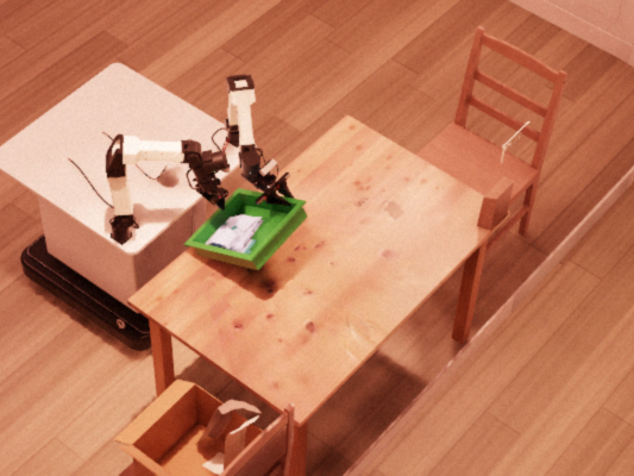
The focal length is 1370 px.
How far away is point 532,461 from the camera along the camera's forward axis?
5.070m

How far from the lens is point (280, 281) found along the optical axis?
463.7 centimetres

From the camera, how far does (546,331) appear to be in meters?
5.465

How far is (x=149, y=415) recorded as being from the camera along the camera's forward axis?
4.396 meters

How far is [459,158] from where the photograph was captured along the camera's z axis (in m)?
5.464

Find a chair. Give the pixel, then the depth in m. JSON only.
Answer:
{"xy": [458, 162], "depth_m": 5.450}

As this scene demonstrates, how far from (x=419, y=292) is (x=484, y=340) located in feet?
2.881

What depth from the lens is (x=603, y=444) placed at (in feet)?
16.820

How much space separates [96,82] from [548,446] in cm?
219.5

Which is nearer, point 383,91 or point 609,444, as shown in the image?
point 609,444

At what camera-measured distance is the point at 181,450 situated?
453.8cm

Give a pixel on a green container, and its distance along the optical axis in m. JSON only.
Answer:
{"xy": [287, 215], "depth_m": 4.515}

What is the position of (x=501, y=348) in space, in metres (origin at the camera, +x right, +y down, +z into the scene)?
(0.731, 0.436, 5.404)

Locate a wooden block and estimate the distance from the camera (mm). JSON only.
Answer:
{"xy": [496, 199], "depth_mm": 4692}

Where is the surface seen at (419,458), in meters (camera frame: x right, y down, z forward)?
(0.380, 0.819, 5.061)

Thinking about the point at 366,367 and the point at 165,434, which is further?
the point at 366,367

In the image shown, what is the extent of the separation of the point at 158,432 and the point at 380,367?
119.4cm

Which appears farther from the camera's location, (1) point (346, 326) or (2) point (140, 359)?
(2) point (140, 359)

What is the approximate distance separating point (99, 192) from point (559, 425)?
1933 millimetres

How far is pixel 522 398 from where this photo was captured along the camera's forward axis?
17.232ft
